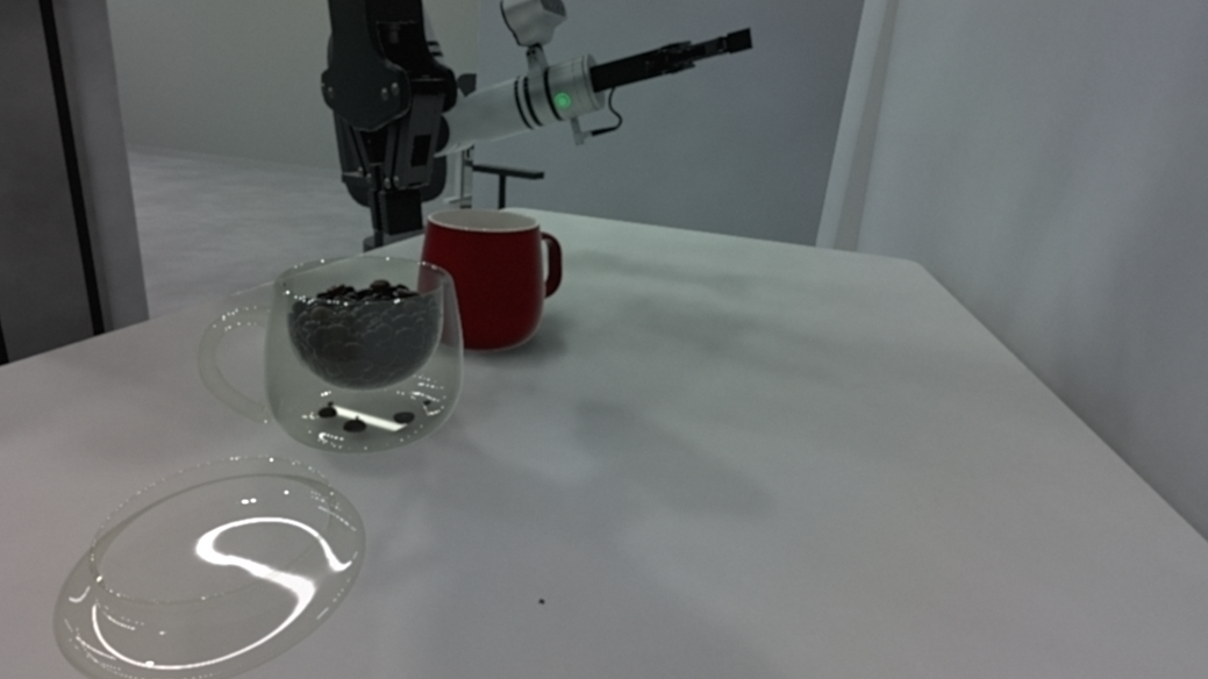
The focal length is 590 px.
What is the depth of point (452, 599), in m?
0.201
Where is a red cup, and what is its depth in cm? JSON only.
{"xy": [512, 298], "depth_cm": 38.7}
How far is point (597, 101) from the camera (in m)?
0.595
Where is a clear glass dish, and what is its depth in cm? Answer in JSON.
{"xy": [124, 622], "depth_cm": 16.5}
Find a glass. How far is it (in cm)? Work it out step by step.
Location: (408, 358)
Endpoints: (197, 355), (462, 355)
Span in pixels = 462 - 197 = 265 px
Actual span ~ 12.1 cm
Depth = focal length * actual span / span in pixels = 590 * 12.1 / 265 = 26.9 cm
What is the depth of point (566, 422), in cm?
32.0
